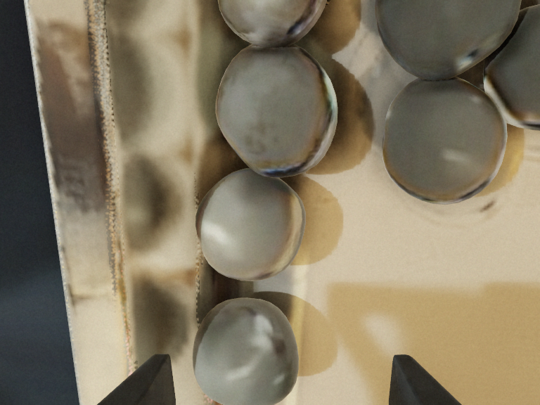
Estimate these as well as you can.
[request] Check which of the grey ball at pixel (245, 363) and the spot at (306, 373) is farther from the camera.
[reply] the spot at (306, 373)
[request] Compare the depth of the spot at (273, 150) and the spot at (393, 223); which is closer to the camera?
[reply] the spot at (273, 150)
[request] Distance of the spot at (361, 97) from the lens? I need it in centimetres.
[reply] 14.3 cm
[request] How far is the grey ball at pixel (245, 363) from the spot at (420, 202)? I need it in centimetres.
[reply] 6.4 cm
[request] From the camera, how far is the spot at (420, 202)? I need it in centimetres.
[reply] 15.6 cm
